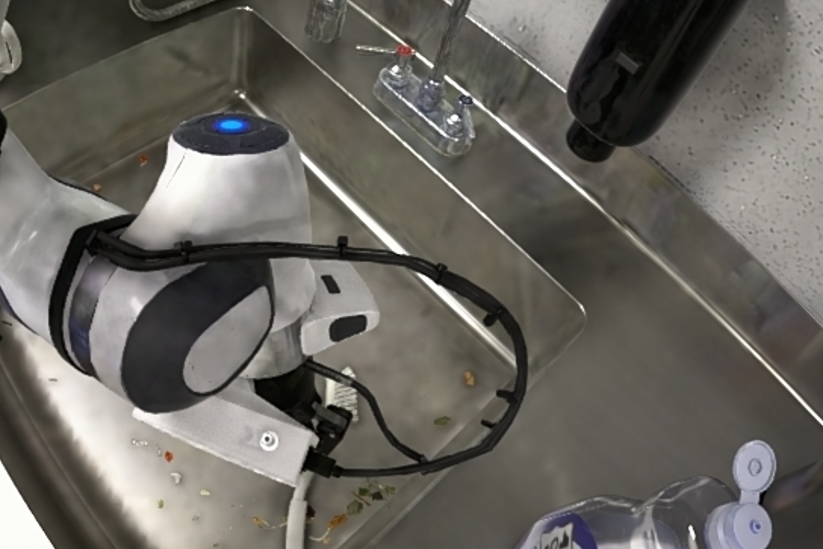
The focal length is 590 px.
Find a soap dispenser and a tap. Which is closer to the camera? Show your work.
Soap dispenser: pixel (670, 44), depth ≈ 43.8 cm
Tap: pixel (410, 109), depth ≈ 68.0 cm
Depths: 43.8 < 68.0
Closer: soap dispenser
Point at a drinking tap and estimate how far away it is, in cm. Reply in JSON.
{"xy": [333, 2], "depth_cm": 68.5}
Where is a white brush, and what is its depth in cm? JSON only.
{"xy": [298, 546], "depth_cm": 54.3}
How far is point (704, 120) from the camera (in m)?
0.559
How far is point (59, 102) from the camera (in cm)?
59.5
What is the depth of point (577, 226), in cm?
68.4
